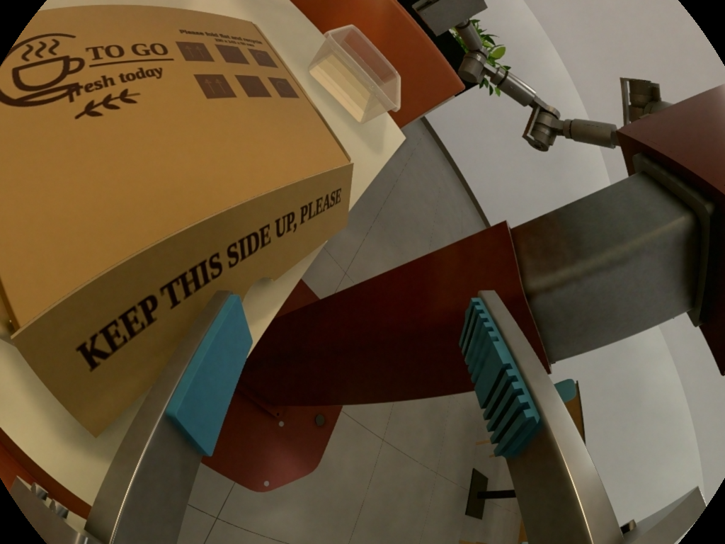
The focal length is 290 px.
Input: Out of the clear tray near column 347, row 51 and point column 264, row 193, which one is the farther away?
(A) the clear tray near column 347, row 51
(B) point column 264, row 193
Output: (A)
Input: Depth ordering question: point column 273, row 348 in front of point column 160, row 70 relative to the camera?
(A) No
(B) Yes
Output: (A)
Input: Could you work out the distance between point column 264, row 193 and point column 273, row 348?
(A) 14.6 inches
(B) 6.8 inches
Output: (A)
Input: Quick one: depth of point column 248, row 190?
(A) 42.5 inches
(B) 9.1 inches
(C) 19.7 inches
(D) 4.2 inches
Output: (D)
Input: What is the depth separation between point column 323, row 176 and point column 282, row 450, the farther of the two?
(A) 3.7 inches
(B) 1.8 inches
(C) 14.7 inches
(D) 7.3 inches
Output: (C)
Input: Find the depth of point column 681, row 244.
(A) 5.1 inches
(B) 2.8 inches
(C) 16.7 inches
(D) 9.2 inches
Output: (A)
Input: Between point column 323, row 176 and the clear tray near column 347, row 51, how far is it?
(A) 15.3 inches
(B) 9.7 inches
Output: (A)
